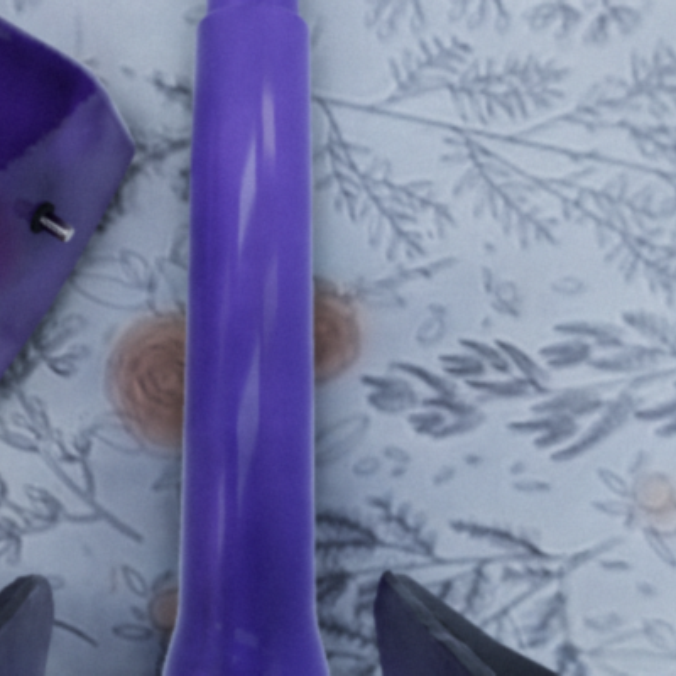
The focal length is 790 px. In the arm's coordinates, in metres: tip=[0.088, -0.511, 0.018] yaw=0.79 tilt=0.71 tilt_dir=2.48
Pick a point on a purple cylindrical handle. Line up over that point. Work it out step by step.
Purple cylindrical handle: at (269, 463)
Going straight down, the gripper lands at: (233, 510)
Gap right in the image ≈ 0.008 m
Gap up in the image ≈ 0.011 m
Image right, in the arm's axes = (cos(yaw), sin(yaw)) = (cos(0.79), sin(0.79)) = (0.704, 0.710)
Image up, in the arm's axes = (-sin(yaw), cos(yaw)) = (-0.710, 0.704)
Move = gap right * image right + gap up * image up = 0.008 * (0.704, 0.710) + 0.011 * (-0.710, 0.704) = (-0.002, 0.013) m
Target = tip + move = (0.088, -0.511) + (-0.002, 0.013) = (0.086, -0.498) m
Length of the move = sqrt((-0.002)^2 + 0.013^2) = 0.013 m
Lined up before the move (within 0.02 m)? 0.013 < 0.02, so yes
